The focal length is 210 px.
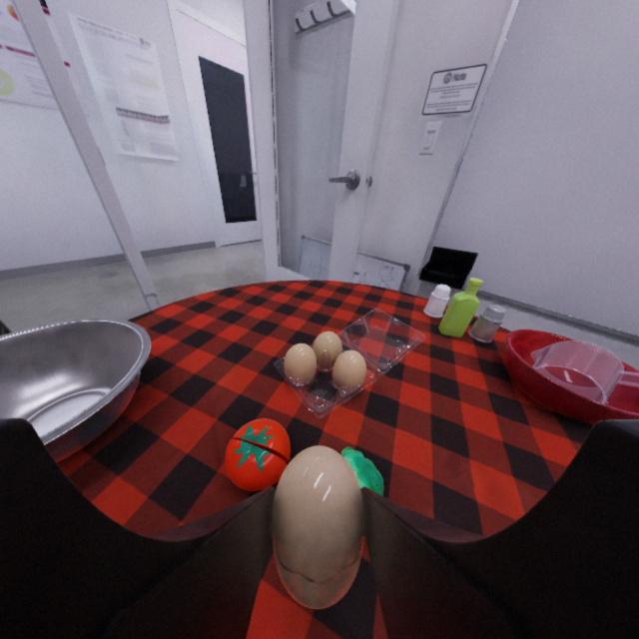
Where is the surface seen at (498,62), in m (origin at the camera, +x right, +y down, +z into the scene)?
(0.659, -0.945, 0.766)

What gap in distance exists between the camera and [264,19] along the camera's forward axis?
43.16 inches

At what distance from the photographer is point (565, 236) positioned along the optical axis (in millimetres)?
820

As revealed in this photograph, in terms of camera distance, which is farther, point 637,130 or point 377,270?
point 377,270

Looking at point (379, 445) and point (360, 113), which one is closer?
point (379, 445)

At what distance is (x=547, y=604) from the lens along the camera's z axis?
22 mm

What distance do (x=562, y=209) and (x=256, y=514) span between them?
4.254ft

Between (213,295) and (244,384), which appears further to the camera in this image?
(213,295)

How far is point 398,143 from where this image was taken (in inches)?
41.92

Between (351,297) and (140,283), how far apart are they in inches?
55.93

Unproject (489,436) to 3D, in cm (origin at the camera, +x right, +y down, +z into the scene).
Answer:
(21.0, 14.5, 25.8)

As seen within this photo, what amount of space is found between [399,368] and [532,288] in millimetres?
1043

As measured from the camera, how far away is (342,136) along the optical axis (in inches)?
41.70

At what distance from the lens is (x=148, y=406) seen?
0.259m

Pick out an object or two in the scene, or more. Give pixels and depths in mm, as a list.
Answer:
- red tomato [251, 462]: 180 mm
- translucent shaker [483, 329]: 409 mm
- clear egg carton [385, 349]: 353 mm
- green bottle [455, 321]: 410 mm

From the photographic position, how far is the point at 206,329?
0.391 meters

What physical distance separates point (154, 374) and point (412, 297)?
1.905ft

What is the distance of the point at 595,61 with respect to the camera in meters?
0.649
